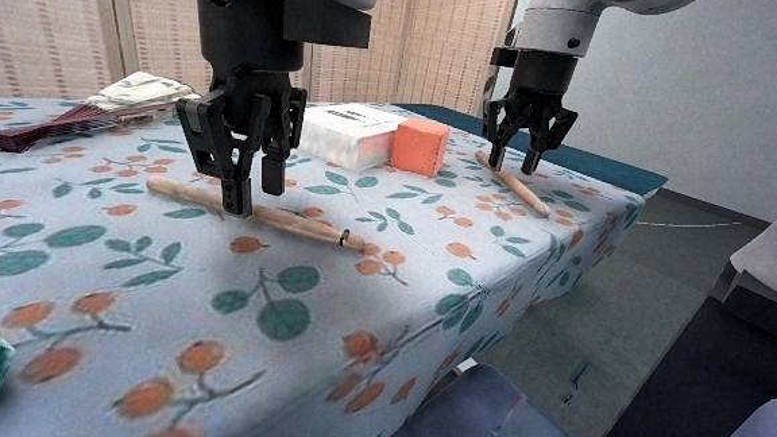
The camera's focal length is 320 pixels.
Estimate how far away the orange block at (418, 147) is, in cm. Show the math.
Physical size: about 8.7 cm
Endpoints: (413, 172), (425, 120)
Apparent size = sqrt((425 - 413)^2 + (172 - 120)^2) = 53 px
Distance from the camera = focal length * physical size / apparent size = 320 * 8.7 / 53 = 52.5 cm
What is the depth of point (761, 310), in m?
0.277
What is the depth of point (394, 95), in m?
1.440
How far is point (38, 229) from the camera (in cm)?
25.8
